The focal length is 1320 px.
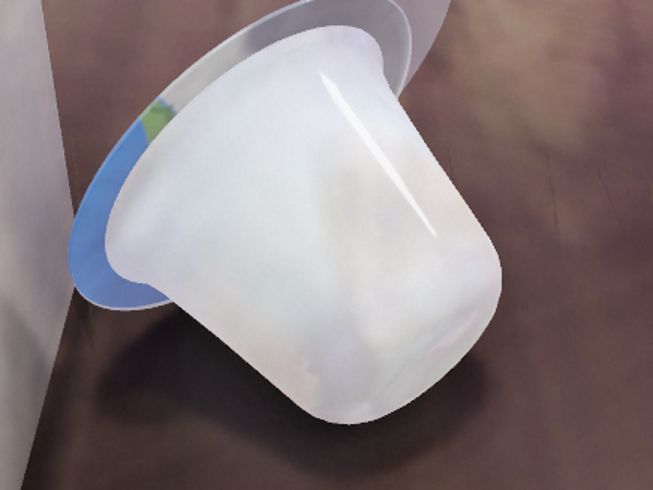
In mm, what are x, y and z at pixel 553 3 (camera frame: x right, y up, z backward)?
(40, 43, -240)

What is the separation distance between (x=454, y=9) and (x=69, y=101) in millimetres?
72

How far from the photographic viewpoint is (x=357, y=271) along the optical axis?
0.13 metres

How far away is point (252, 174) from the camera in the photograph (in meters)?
0.14

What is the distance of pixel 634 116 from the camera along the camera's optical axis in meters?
0.21

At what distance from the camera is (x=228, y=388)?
0.514 ft

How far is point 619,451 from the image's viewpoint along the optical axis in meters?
0.15

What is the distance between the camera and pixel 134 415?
0.15 m

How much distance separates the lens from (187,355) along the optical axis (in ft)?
0.53

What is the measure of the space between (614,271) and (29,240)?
0.07 metres

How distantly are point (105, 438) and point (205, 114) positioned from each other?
4.0 centimetres

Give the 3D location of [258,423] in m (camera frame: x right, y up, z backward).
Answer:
(-0.008, -0.020, -0.152)

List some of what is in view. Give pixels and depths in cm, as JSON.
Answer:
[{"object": "white jelly cup", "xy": [298, 117], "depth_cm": 13.7}]

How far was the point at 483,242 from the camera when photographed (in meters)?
0.14
